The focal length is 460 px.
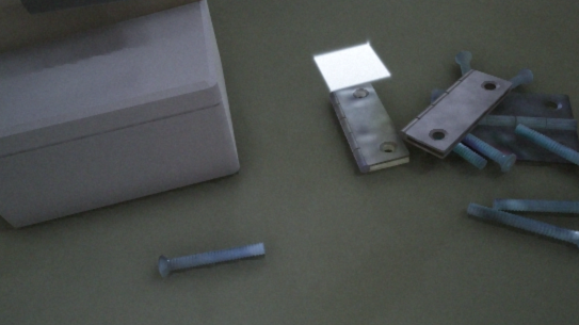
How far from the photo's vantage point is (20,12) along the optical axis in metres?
0.166

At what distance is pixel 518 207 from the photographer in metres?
0.140

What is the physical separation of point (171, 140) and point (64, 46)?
0.059 metres

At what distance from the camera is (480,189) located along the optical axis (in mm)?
151

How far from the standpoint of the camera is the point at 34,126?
140 mm

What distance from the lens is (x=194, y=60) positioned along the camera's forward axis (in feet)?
0.495

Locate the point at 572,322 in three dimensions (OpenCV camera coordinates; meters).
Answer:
(0.073, 0.041, 0.117)

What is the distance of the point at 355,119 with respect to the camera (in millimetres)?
177

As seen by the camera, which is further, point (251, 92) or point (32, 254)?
point (251, 92)

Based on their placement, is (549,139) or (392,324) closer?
(392,324)

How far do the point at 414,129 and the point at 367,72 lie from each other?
55 mm

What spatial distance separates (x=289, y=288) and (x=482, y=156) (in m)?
0.081

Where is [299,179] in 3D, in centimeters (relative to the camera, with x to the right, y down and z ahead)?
(0.4, 0.6, 16.6)

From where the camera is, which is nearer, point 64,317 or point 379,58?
point 64,317

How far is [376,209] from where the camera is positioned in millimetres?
152

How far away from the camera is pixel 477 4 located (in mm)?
234

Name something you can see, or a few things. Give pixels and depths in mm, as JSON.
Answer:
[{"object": "folded hinge", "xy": [354, 118], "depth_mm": 178}, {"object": "silver metal hinge", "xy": [466, 99], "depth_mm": 167}, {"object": "loose silver screw", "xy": [248, 250], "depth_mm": 143}, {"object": "white box", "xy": [25, 117], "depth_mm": 141}]

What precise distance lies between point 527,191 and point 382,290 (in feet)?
0.197
